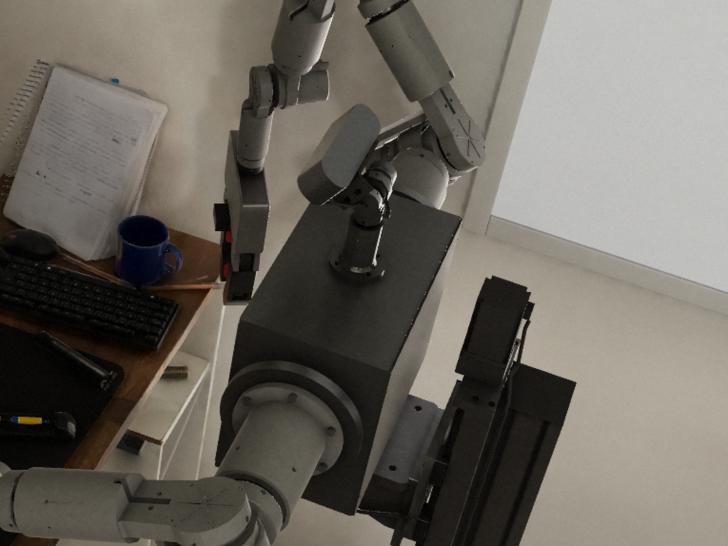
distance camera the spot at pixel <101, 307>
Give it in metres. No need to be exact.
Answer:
Roughly 2.5 m.
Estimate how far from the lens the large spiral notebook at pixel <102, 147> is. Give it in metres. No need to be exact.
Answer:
Roughly 2.6 m.
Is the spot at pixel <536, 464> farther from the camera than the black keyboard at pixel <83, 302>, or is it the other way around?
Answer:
The black keyboard at pixel <83, 302>.
